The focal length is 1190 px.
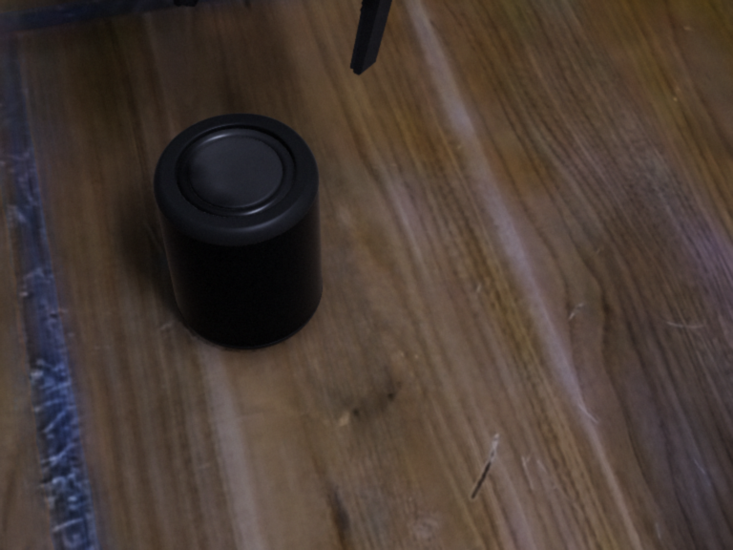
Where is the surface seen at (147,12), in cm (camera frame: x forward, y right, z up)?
(77.4, -14.3, 17.1)

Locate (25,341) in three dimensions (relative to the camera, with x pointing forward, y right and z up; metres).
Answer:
(0.628, -0.180, -0.035)

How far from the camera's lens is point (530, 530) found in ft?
1.870

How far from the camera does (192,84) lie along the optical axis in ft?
2.420

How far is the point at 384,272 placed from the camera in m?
0.657

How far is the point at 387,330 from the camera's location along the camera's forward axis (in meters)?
0.635

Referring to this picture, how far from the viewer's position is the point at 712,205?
0.687m

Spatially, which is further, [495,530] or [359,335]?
[359,335]

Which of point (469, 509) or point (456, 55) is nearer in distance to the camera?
point (469, 509)

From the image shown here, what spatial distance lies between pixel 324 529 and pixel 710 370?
8.64 inches

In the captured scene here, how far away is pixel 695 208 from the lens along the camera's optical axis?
0.686 m

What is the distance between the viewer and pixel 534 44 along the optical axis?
2.501 feet

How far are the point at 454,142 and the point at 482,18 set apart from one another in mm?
110

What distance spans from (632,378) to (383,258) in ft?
0.493

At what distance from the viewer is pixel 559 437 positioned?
59.9 centimetres

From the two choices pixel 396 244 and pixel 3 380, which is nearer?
pixel 3 380

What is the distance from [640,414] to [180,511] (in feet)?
0.775
